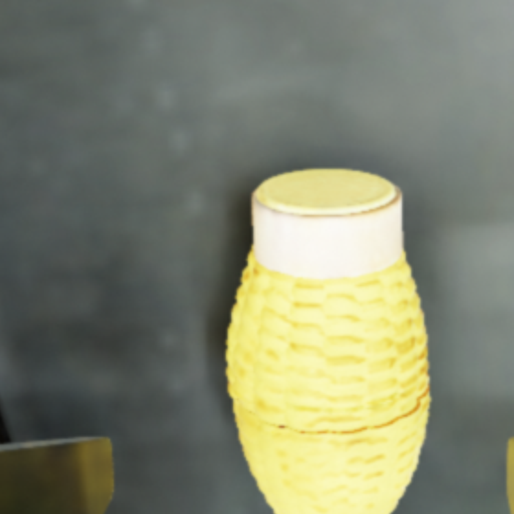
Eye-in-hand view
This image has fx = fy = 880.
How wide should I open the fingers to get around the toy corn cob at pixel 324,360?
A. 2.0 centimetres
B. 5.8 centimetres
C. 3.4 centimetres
C
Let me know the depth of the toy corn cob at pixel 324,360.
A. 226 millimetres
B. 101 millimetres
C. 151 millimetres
C
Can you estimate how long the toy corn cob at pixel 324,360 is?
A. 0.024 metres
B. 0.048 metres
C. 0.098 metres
B
